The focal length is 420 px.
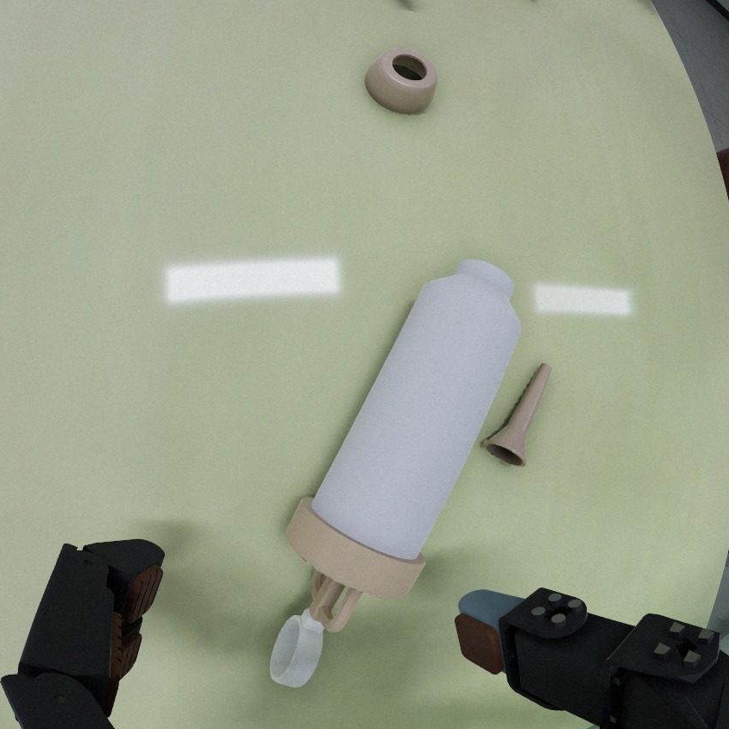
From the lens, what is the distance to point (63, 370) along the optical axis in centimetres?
15.1

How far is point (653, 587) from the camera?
0.781ft

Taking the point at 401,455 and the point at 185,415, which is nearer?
the point at 401,455

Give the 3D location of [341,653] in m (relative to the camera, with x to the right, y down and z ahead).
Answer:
(-0.010, 0.148, 0.180)

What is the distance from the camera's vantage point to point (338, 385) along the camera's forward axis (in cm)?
18.0

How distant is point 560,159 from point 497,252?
0.085 metres

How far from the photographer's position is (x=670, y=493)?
0.780 feet

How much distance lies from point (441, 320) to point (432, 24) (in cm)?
19.8

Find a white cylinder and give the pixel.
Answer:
(348,540)

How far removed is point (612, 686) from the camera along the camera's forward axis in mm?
64

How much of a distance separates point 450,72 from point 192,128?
0.145 metres

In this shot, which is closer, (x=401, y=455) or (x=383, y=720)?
(x=401, y=455)

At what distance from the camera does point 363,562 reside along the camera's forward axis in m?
0.127

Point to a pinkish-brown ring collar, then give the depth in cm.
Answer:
(387, 91), 17.6 cm

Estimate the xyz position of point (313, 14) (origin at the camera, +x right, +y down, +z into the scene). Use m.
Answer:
(-0.025, -0.199, 0.178)

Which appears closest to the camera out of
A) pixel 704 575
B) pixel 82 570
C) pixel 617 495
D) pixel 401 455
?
pixel 82 570

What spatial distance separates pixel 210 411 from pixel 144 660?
0.140m

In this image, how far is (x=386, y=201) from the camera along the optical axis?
7.33 inches

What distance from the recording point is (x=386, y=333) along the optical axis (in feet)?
0.608
